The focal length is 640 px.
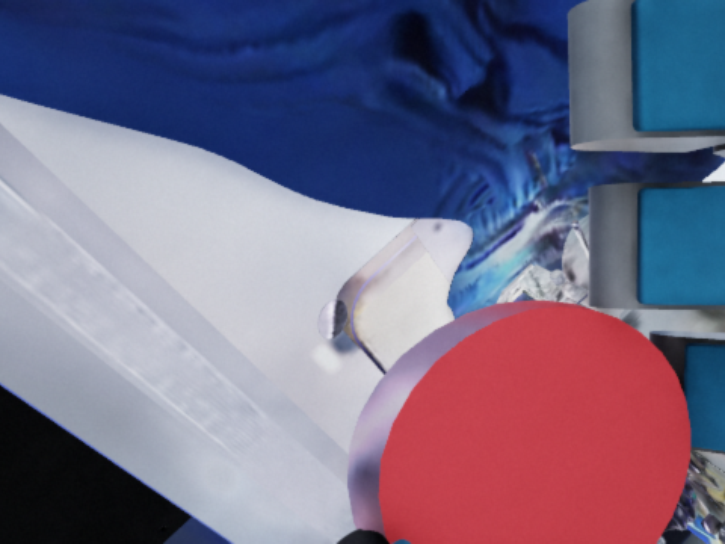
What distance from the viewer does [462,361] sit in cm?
11.4

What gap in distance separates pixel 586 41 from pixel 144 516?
0.751 meters

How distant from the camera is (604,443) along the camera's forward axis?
0.124 metres

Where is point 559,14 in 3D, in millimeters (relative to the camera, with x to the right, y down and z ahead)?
(86, -112, 275)

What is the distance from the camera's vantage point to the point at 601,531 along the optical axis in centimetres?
12.3

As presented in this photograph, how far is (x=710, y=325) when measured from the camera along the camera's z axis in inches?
9.15

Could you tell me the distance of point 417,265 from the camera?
1.026 ft

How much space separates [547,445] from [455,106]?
0.615 feet

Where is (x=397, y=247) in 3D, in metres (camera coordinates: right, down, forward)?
(0.017, -0.012, 0.304)

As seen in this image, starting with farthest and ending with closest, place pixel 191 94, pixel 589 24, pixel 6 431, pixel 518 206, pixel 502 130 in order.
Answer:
pixel 6 431
pixel 518 206
pixel 502 130
pixel 191 94
pixel 589 24

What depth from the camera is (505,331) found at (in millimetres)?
118

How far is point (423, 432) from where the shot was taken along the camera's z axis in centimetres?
11.0

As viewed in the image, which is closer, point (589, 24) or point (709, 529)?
point (589, 24)

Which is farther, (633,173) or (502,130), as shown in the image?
(633,173)

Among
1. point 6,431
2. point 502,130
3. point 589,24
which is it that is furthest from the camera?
point 6,431

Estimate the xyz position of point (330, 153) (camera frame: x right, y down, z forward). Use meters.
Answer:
(-0.013, -0.047, 0.256)

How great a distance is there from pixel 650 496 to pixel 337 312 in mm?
189

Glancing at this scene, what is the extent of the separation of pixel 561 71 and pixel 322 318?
0.517 feet

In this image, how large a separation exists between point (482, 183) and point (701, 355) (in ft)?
0.601

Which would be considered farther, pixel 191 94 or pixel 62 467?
pixel 62 467

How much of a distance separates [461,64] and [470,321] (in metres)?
0.171

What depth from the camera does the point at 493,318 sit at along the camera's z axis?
11.9 centimetres

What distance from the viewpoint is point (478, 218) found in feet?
1.034
